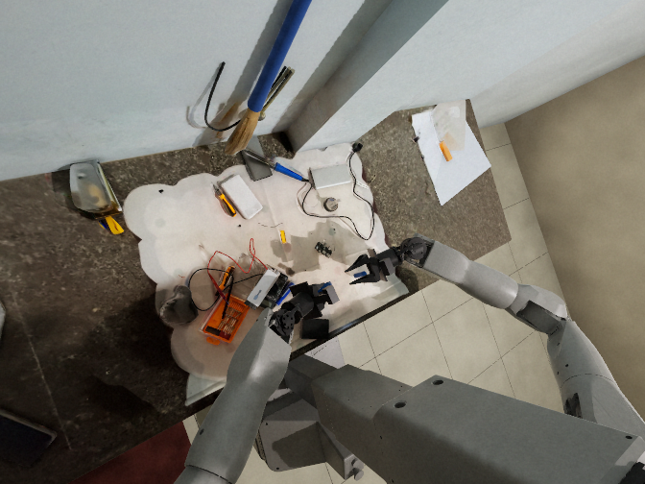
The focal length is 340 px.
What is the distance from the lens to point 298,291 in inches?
36.39

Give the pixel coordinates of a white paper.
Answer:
(465, 163)

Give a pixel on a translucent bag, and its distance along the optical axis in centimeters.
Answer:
[455,138], 151.5 centimeters

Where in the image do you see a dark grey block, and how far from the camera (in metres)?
(255, 170), 1.086 metres

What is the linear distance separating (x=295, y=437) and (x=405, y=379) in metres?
0.984

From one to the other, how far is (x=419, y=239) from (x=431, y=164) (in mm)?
579

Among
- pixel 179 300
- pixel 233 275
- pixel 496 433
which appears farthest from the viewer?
pixel 233 275

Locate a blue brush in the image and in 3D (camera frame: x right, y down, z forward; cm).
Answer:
(284, 37), at (-6.6, -35.7, 58.7)

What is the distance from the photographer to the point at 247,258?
1.054 meters

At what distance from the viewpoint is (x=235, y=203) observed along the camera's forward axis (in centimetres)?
104.7

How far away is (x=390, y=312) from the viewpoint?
2.144m

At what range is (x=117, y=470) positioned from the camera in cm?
145.4

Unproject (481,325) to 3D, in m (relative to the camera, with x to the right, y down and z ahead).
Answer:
(1.158, 0.603, 2.473)

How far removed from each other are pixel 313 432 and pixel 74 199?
115.7 cm

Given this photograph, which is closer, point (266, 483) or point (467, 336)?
point (266, 483)

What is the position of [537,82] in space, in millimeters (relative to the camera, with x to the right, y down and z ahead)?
(1146, -851, 1765)

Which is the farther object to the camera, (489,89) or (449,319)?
(449,319)

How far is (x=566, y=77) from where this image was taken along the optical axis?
1898 millimetres

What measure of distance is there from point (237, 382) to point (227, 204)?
1.759ft

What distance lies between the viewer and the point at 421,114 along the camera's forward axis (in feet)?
4.771

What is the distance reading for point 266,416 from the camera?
141.4 centimetres
